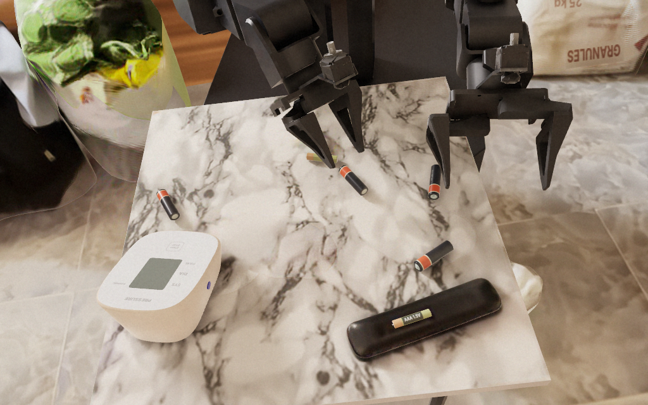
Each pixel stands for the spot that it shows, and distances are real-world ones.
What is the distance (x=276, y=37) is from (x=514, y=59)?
0.259m

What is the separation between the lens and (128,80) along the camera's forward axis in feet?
3.483

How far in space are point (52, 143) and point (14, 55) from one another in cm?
21.7

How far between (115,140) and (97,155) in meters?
0.096

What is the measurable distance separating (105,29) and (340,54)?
79.5cm

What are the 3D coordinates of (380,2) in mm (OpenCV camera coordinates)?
(147, -524, 1269)

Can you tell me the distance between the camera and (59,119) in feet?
3.963

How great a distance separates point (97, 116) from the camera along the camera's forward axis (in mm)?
1121

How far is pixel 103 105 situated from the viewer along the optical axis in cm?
111.4

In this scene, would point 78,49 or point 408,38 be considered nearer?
point 78,49

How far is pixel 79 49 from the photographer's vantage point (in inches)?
41.83

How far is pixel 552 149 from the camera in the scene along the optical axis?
0.504 m

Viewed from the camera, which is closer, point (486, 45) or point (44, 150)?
point (486, 45)

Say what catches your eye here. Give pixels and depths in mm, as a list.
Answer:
- black bag (30,159): 1196 mm
- stuffed bag (114,134): 1155 mm
- black elongated slab (411,324): 507 mm
- battery (347,172): 637 mm
- blood pressure monitor (152,295): 492 mm

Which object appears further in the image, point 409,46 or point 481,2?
point 409,46

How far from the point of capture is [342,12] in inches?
49.52

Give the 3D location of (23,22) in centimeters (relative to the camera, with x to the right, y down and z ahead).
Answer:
(-67.0, -40.1, 107.6)

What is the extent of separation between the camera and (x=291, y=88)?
573 millimetres
